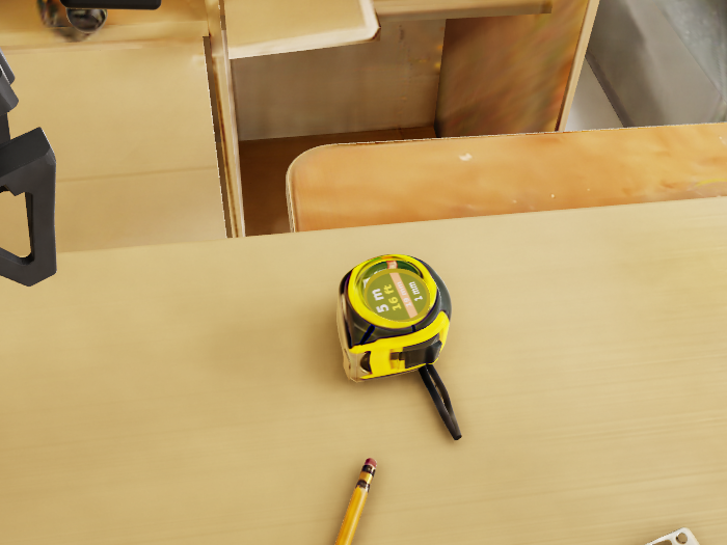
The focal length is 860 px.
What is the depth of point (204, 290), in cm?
53.5
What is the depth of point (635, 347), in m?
0.518
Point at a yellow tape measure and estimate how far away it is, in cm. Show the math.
Pixel: (386, 291)
Edges: (342, 353), (444, 345)
Span in the image = sqrt((444 - 342)^2 + (353 - 345)^2) = 102 px
True span ≈ 5.7 cm
Distance = focal length * true span / span in the image = 860 * 5.7 / 102 = 48.1 cm
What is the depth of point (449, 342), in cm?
51.5
